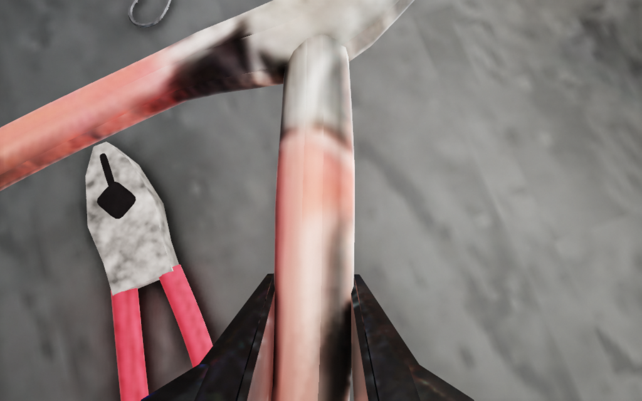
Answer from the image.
The distance from the camera to the surface at (375, 284) is 15.4 centimeters.
From the viewpoint, the surface at (26, 71) is farther than the pliers near (257, 48) by approximately 10.2 centimeters.
The surface at (448, 236) is at a depth of 15.7 centimeters.
The surface at (2, 108) sits 16.8 centimeters from the camera.
From the lens, the surface at (523, 21) is about 17.6 centimeters away.
From the viewpoint of this photo, the surface at (375, 69) is 17.1 centimeters away.
